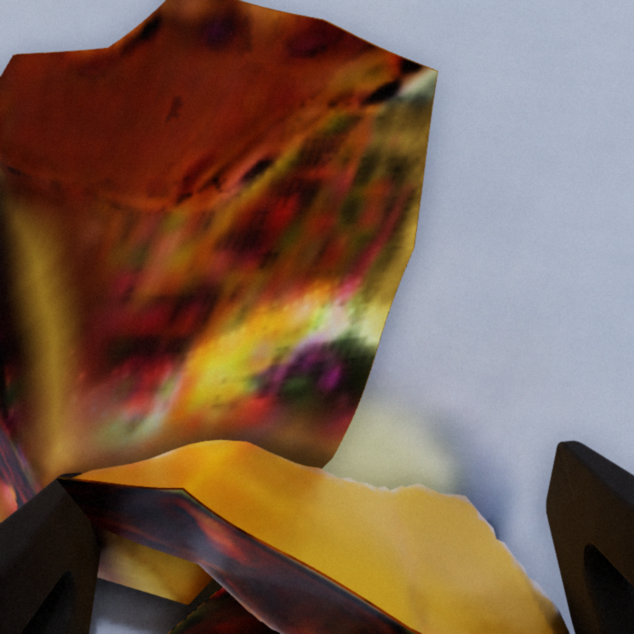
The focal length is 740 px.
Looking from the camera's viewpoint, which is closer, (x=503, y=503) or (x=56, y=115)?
(x=56, y=115)

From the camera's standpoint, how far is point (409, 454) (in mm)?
135

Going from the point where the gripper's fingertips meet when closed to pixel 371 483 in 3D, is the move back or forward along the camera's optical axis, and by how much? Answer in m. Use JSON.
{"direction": "forward", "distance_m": 0.021}

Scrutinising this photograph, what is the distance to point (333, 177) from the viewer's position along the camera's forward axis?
0.347 ft

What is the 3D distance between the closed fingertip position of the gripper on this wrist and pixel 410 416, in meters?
0.028

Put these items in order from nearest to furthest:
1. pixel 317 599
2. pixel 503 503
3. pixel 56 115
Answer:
1. pixel 317 599
2. pixel 56 115
3. pixel 503 503

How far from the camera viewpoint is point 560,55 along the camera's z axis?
136 mm

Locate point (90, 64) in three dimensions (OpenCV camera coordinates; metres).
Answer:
(-0.032, -0.036, 0.106)

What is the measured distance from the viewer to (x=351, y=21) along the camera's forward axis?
0.445 feet

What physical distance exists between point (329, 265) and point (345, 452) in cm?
4.2

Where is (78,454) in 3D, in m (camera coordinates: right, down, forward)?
(-0.034, 0.020, 0.107)

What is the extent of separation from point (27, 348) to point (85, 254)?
0.017 metres

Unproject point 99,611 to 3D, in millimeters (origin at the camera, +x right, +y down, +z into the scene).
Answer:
(-39, 53, 133)

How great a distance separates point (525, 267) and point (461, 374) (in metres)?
0.023

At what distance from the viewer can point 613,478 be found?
9.4cm

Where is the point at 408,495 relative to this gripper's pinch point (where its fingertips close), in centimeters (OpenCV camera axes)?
(1.4, 0.2, 0.4)

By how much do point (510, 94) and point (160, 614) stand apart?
114 mm

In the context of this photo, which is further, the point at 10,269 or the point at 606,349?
the point at 606,349

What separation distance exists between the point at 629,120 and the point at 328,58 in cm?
6.6

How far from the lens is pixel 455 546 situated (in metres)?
0.107

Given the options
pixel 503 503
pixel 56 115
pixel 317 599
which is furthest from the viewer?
pixel 503 503

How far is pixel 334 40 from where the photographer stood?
0.329ft

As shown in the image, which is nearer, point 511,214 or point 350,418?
point 350,418

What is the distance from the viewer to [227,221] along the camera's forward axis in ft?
0.347

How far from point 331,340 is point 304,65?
0.039m

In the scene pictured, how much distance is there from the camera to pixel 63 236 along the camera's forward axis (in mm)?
109

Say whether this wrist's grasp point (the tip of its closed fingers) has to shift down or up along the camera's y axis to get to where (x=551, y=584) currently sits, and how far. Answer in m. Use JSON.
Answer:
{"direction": "down", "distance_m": 0.023}
